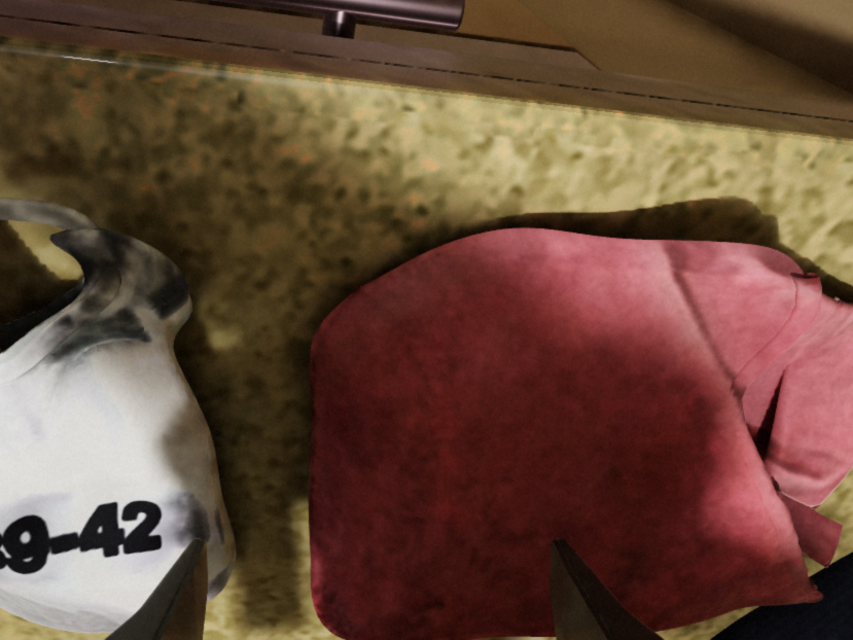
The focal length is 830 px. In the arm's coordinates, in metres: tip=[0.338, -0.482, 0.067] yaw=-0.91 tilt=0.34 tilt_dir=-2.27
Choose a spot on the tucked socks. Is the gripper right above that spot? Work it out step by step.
Tucked socks: at (47, 445)
Where the gripper would land: (364, 443)
Gap right in the image ≈ -0.071 m
Gap up in the image ≈ 0.021 m
Image right, in the arm's axes = (cos(yaw), sin(yaw)) = (cos(-0.91), sin(-0.91)) = (0.614, -0.790)
Image up, in the arm's axes = (-sin(yaw), cos(yaw)) = (0.790, 0.614)
Move = gap right · image right + gap up · image up = -0.071 · (0.614, -0.790) + 0.021 · (0.790, 0.614) = (-0.027, 0.069) m
Target = tip + move = (0.338, -0.482) + (-0.027, 0.069) = (0.311, -0.413) m
Distance to move = √((-0.027)² + 0.069²) = 0.074 m
Lined up (within 0.02 m)? 0.074 ≥ 0.02, so no
